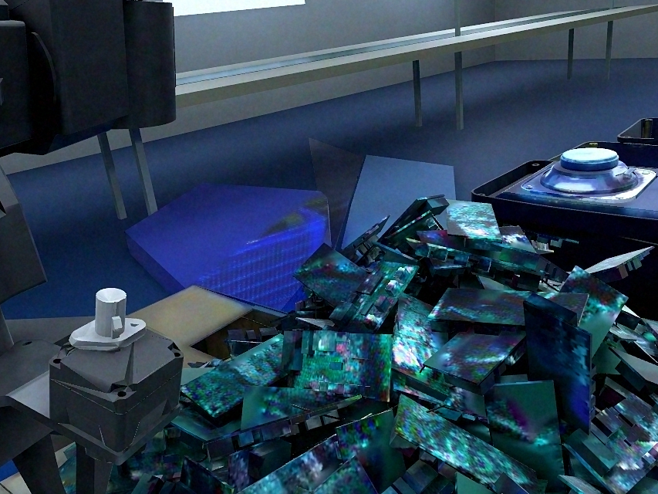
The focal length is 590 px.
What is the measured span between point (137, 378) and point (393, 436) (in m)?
0.155

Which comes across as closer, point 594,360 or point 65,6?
point 65,6

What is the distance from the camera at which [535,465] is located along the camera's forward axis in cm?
30.7

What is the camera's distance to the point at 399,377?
1.010 ft

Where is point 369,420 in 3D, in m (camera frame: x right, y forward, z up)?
(0.020, 0.282, -0.083)

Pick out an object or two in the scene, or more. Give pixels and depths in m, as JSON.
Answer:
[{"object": "dark speaker housing", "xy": [546, 191], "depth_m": 0.540}, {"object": "loose circuit board", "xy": [323, 351], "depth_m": 0.331}]

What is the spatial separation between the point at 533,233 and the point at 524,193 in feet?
0.452

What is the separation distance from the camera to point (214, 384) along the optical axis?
336mm

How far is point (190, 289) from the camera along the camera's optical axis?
1518 millimetres

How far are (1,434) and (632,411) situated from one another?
305 millimetres

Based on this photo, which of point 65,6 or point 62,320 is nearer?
point 62,320

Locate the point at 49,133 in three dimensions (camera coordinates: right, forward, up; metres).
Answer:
(-0.156, 0.334, 0.063)

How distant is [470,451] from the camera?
0.284m

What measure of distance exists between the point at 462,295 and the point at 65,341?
0.690ft

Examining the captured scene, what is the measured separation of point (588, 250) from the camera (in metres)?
0.515

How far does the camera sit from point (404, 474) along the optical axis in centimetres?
28.1

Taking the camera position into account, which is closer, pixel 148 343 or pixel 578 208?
pixel 148 343

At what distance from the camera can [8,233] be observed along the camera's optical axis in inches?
8.05
